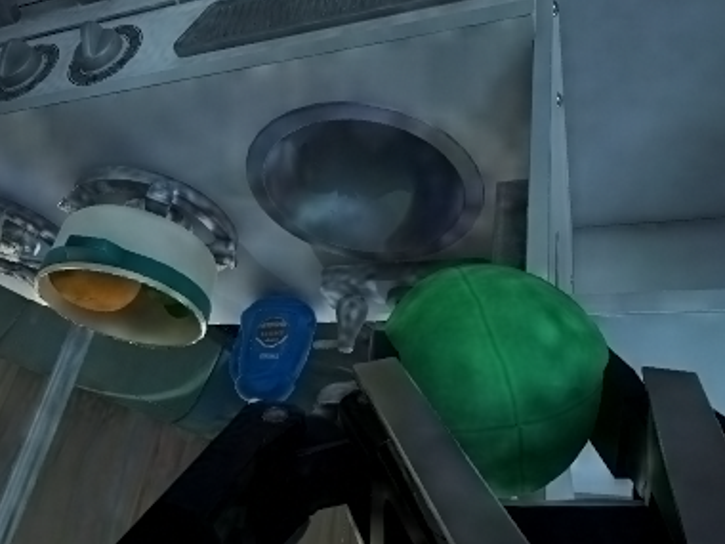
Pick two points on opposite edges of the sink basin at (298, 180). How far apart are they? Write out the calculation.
Actual size ~ 16.4 cm
Opposite edges: (248, 151), (480, 209)
Size in pixels = sqrt((480 - 248)**2 + (209 - 151)**2) = 239 px
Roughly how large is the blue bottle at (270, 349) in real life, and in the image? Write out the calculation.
Actual size ~ 10.0 cm
Opposite edges: (257, 398), (285, 296)
Size in pixels = sqrt((285 - 257)**2 + (398 - 296)**2) = 106 px
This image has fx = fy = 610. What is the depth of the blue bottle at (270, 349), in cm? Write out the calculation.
Distance = focal length * actual size / size in pixels = 610 * 10.0 / 106 = 57.5 cm
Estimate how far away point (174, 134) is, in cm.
40.3
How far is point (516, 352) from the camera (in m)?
0.136
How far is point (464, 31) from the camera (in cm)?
30.4
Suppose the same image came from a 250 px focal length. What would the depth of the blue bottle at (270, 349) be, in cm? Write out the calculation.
Distance = focal length * actual size / size in pixels = 250 * 10.0 / 106 = 23.6 cm
